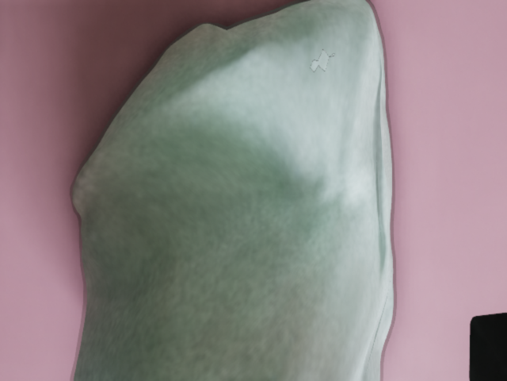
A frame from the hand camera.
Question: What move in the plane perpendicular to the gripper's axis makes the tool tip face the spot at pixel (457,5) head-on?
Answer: 2.7 inches to the right and 3.4 inches up in the end effector's frame.

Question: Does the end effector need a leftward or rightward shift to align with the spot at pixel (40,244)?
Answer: The answer is left.

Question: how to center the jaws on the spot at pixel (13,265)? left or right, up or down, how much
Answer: Shift it 2.9 inches to the left and 0.2 inches up.

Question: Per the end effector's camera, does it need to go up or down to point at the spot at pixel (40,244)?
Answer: Go up to aim at the spot at pixel (40,244).

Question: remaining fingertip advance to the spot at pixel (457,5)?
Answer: It's 1.8 inches.

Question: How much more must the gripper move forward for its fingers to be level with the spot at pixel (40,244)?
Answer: Roughly 2.1 inches.

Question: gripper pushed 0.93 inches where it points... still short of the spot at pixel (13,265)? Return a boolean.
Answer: true

